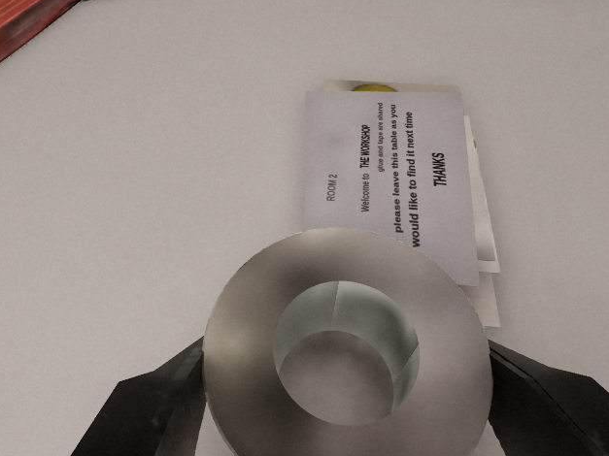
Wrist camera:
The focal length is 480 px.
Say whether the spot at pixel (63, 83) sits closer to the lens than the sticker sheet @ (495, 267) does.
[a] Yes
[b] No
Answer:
b
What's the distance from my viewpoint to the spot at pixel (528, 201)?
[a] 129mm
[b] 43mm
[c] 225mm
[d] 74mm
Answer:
c
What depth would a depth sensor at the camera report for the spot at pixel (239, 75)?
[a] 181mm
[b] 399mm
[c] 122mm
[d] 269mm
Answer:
d
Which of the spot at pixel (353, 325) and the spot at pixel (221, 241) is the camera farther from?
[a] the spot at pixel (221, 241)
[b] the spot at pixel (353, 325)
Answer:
a
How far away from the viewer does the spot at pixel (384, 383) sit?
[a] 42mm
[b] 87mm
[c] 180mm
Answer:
c
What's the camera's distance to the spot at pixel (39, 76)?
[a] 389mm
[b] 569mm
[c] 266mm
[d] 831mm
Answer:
c
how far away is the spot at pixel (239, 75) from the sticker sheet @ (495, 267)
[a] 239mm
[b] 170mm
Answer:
b
